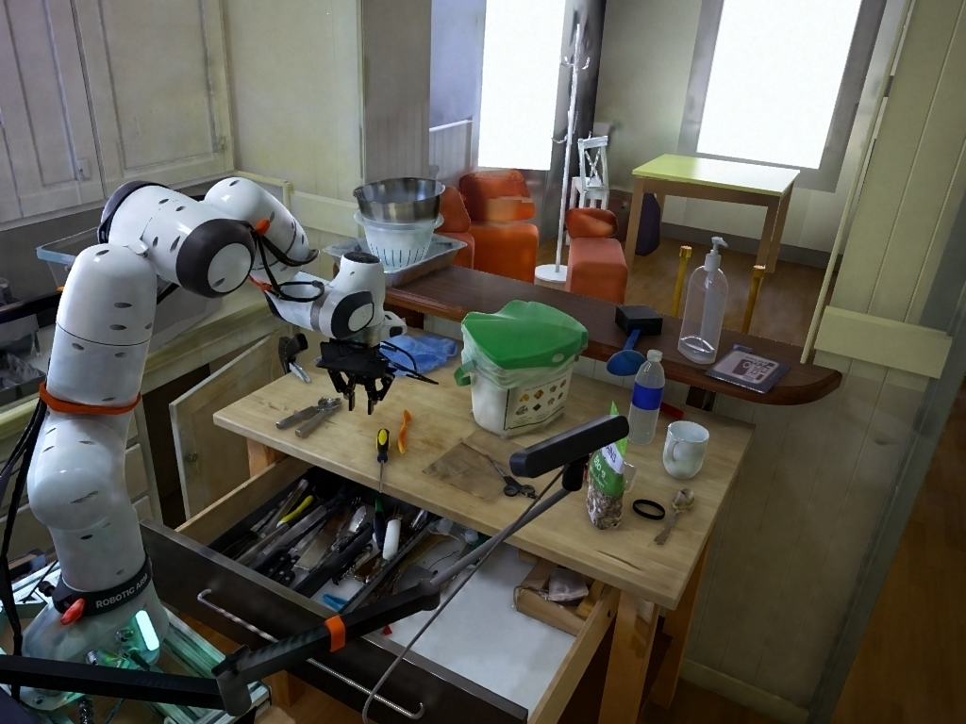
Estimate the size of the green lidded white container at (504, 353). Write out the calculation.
True size ≈ 31.6 cm
Edges: (492, 432), (535, 301)
Size in pixels = √((535 - 492)² + (432 - 301)²) = 138 px
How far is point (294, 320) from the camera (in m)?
1.345
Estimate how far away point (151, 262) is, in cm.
95.0
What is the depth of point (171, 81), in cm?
196.3
